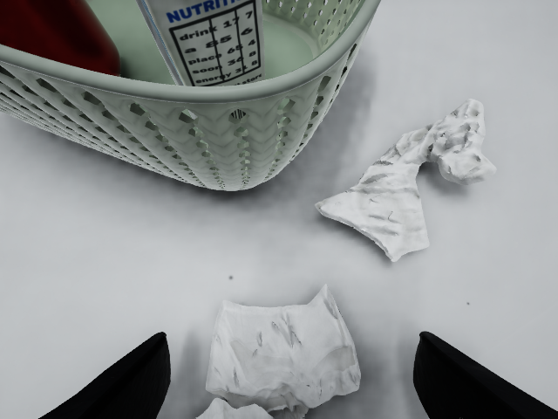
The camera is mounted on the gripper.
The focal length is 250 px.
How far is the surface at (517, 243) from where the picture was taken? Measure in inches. 5.3 inches
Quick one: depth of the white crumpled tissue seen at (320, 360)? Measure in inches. 4.1 inches
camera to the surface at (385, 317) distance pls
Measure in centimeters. 12.3 centimeters
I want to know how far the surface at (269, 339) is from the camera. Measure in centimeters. 11.2 centimeters
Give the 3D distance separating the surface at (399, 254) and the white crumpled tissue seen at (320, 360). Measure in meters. 0.061 meters
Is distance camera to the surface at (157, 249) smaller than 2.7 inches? No
